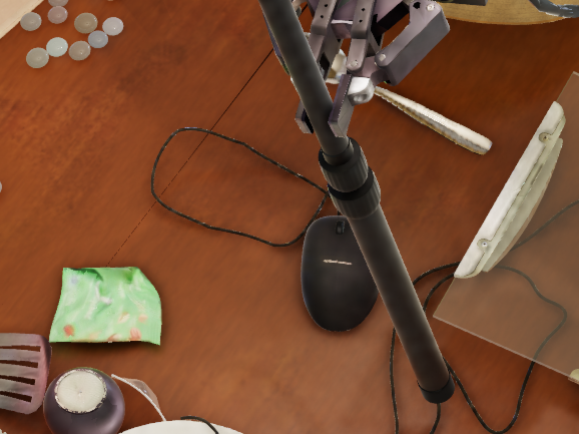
camera range to the black stick located at (x=356, y=188) (meters): 1.76
the green wrapper located at (x=117, y=315) range from camera (meters): 2.13
the spot at pixel (x=139, y=317) depth (meters): 2.13
the spot at pixel (x=295, y=31) camera distance (meters): 1.62
